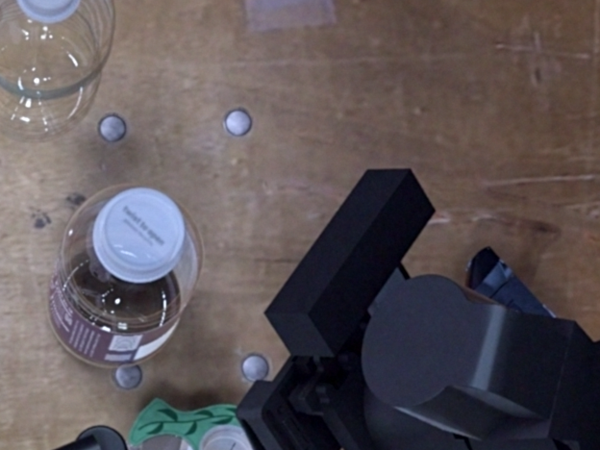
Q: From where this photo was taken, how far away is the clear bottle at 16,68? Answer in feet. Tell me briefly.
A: Somewhere near 4.4 ft.
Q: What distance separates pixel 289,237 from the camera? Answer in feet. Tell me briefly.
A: Depth: 4.9 ft.
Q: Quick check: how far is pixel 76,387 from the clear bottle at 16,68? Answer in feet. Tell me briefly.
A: My estimate is 0.6 ft.
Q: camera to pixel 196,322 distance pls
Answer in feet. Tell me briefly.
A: Pixel 196,322 sits about 4.8 ft away.
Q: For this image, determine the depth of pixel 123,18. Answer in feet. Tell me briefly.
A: I'd say 4.9 ft.
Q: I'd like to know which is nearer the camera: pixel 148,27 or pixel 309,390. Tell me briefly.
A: Going with pixel 309,390.
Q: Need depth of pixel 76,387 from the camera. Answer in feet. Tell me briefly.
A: Pixel 76,387 sits about 4.8 ft away.
